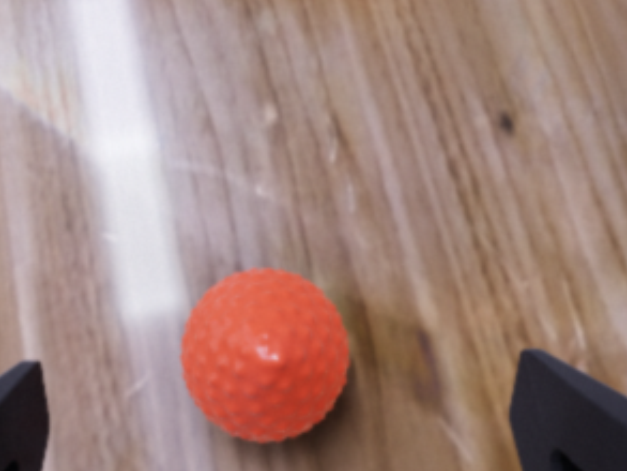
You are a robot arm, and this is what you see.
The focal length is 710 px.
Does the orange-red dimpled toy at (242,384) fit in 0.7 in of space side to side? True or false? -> false
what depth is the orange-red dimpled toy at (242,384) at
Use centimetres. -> 14 cm
